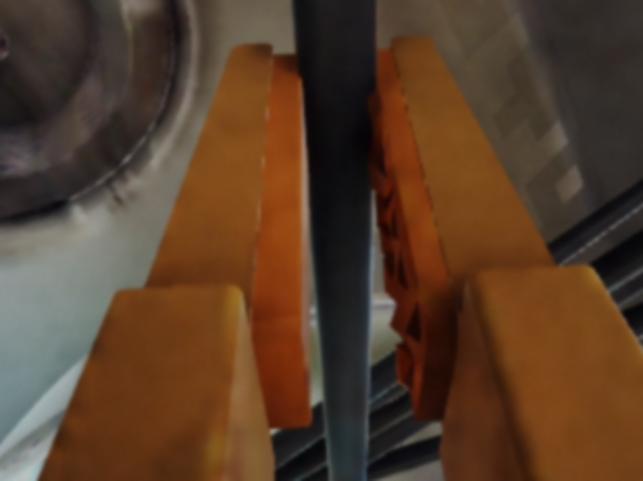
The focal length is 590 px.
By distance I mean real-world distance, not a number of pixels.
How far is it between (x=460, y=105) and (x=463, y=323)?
0.076ft

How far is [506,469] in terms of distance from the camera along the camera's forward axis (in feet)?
0.094

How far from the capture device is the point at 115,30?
18.1 centimetres

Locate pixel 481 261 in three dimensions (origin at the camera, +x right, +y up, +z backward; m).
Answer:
(0.010, -0.001, -0.039)

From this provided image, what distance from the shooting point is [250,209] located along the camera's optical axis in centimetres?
4.3

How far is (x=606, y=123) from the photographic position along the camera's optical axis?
0.868 ft

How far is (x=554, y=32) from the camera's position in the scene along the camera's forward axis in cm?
24.0

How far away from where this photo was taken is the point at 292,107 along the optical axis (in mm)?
53

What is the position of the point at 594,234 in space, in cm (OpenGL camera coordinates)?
(6.0, 0.3, -13.1)

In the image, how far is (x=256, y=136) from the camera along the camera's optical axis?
49 millimetres

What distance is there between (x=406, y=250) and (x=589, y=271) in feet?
0.041

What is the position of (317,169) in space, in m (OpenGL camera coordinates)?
(-0.001, 0.008, -0.063)

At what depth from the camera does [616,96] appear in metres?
0.244

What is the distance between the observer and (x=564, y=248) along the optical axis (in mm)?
134
